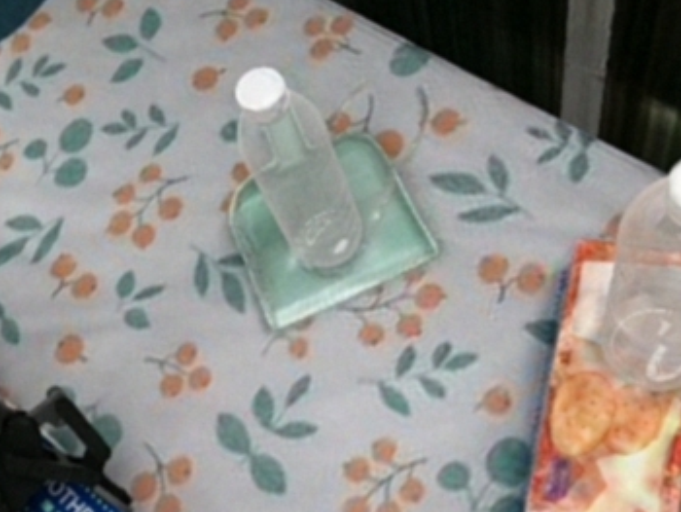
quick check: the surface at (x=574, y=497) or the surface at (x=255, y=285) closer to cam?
surface at (x=574, y=497)
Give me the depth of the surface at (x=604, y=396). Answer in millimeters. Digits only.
626
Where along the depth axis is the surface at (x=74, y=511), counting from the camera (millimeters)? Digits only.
654
